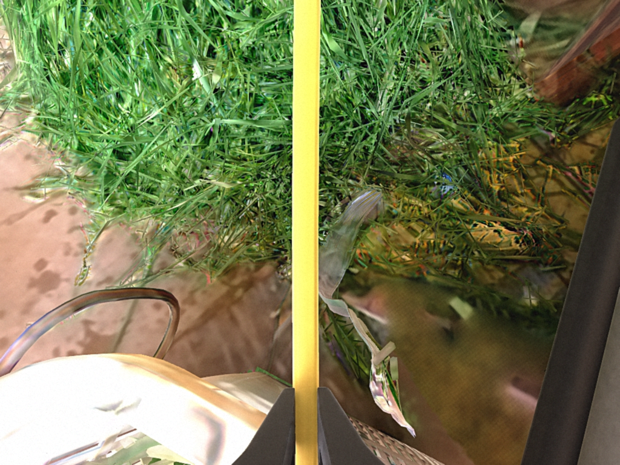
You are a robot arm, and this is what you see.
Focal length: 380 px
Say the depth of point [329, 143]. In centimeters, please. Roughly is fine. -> 56
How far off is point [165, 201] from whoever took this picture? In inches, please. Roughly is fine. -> 22
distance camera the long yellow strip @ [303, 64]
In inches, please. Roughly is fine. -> 4
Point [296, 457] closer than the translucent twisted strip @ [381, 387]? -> Yes
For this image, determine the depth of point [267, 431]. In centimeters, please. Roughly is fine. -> 8
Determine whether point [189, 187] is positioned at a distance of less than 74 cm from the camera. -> Yes
